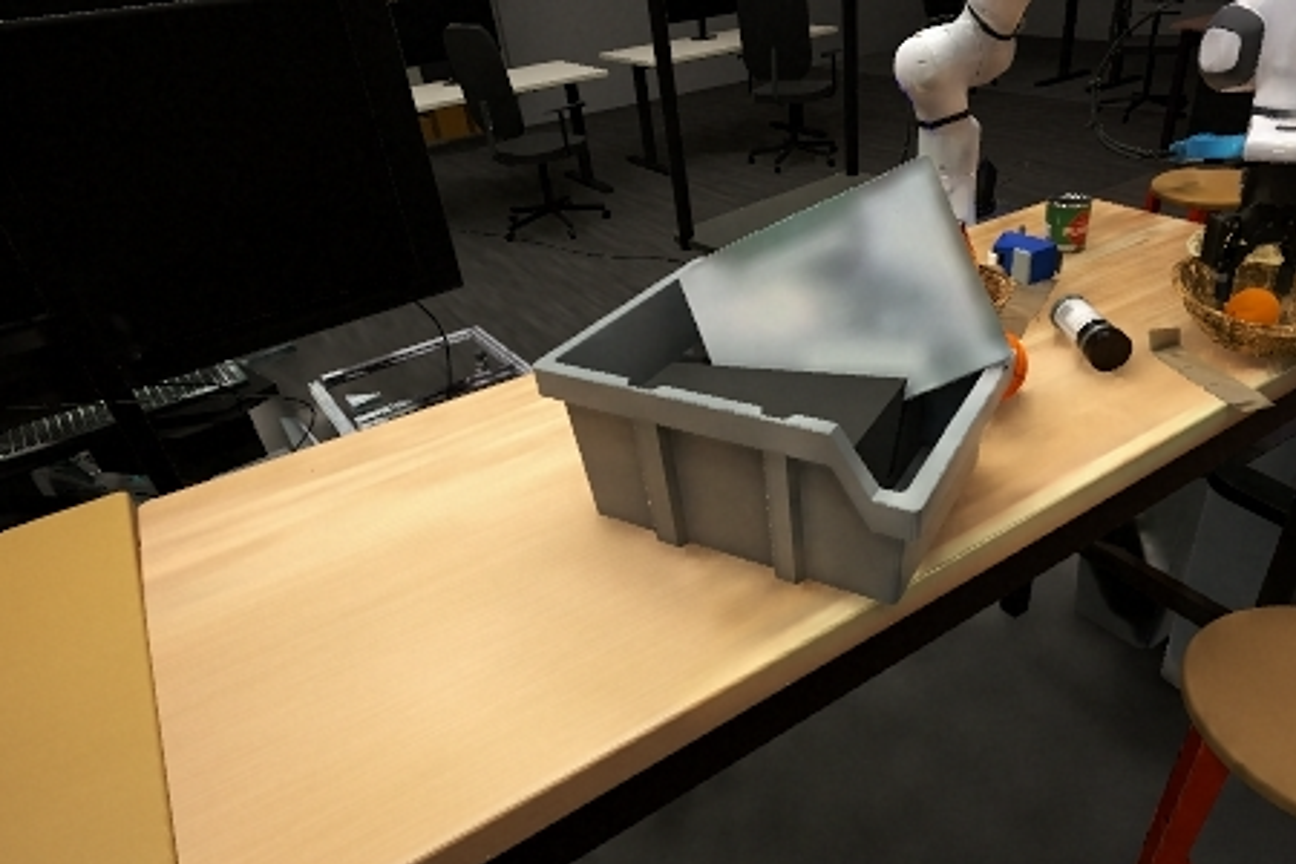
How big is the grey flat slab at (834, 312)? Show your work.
Physical size ≈ 26.1 cm
Opposite edges: (711, 365), (970, 255)
Apparent size = √((970 - 711)² + (365 - 255)²) = 281 px
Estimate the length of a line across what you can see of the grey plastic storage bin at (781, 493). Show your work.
Physical size ≈ 36.8 cm
Opposite edges: (542, 358), (964, 486)
Apparent size = √((964 - 542)² + (486 - 358)²) = 441 px
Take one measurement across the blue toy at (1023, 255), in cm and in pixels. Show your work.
Physical size ≈ 10.2 cm
Opposite edges: (993, 243), (1059, 269)
Apparent size = √((1059 - 993)² + (269 - 243)²) = 71 px
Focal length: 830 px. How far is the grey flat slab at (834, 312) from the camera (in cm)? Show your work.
Distance from the camera = focal length × physical size / apparent size = 830 × 26.1 / 281 = 77.1 cm
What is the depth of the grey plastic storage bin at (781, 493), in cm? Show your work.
Distance from the camera = focal length × physical size / apparent size = 830 × 36.8 / 441 = 69.3 cm
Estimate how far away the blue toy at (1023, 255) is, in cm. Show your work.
Distance from the camera = focal length × physical size / apparent size = 830 × 10.2 / 71 = 119.2 cm
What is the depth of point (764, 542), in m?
0.706
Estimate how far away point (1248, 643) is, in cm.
102.8
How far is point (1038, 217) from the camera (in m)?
1.435
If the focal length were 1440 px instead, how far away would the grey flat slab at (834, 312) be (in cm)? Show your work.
Distance from the camera = focal length × physical size / apparent size = 1440 × 26.1 / 281 = 133.8 cm
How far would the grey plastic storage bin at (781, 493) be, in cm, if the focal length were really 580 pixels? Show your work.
Distance from the camera = focal length × physical size / apparent size = 580 × 36.8 / 441 = 48.4 cm
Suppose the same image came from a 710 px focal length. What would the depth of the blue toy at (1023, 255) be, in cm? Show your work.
Distance from the camera = focal length × physical size / apparent size = 710 × 10.2 / 71 = 102.0 cm
